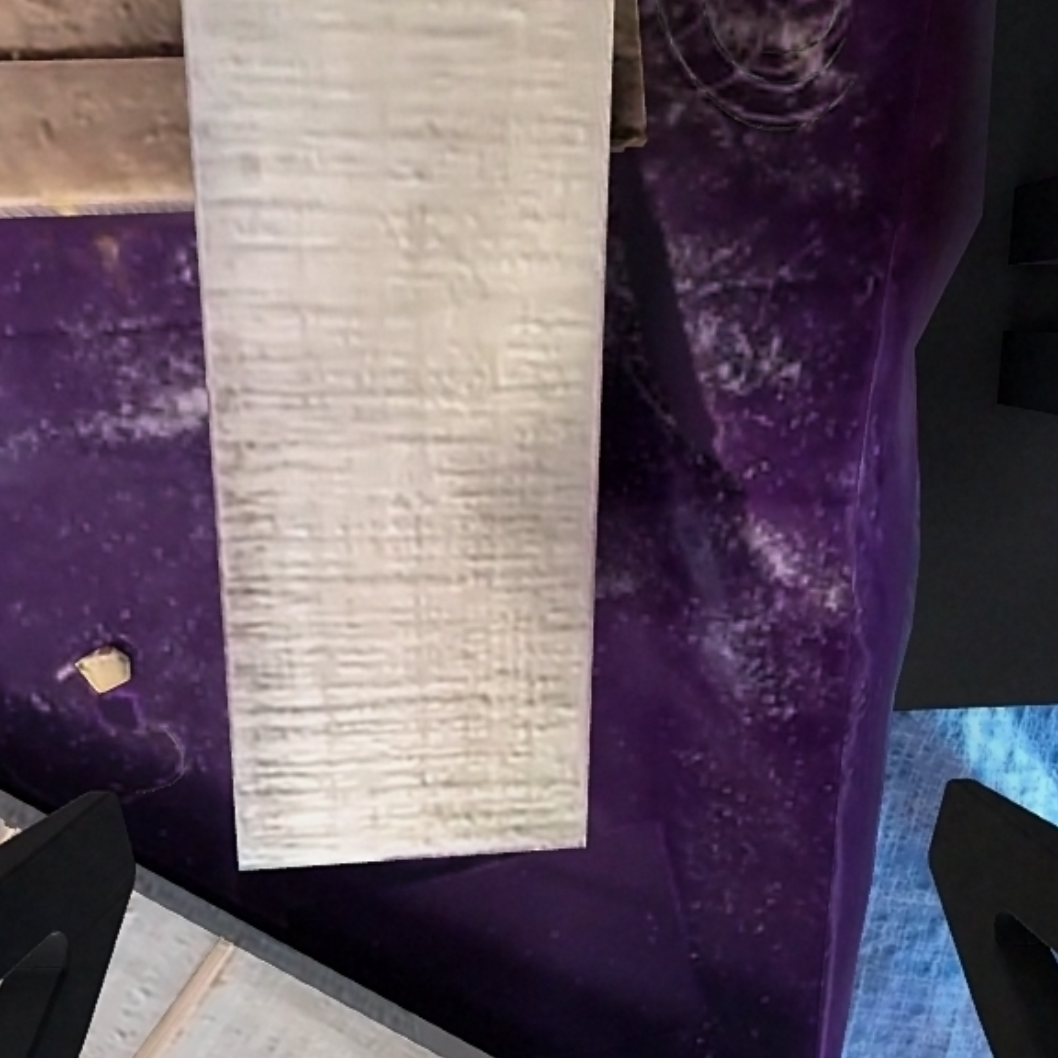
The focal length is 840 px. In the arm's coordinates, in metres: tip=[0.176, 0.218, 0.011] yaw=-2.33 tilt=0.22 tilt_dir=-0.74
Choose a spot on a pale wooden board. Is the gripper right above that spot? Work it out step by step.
Pale wooden board: at (410, 217)
Where the gripper would land: (537, 637)
Offset right in the image ~ -0.023 m
Offset up in the image ~ 0.078 m
Image right, in the arm's axes = (cos(yaw), sin(yaw)) = (cos(-2.33), sin(-2.33)) = (-0.688, -0.725)
Image up, in the arm's axes = (-sin(yaw), cos(yaw)) = (0.725, -0.688)
Move = offset right * image right + offset up * image up = -0.023 * (-0.688, -0.725) + 0.078 * (0.725, -0.688) = (0.072, -0.037) m
New position = tip + move = (0.176, 0.218) + (0.072, -0.037) = (0.248, 0.181) m
Length of the move = sqrt(0.072**2 + (-0.037)**2) = 0.081 m
Lined up (within 0.02 m)? 0.081 >= 0.02, so no
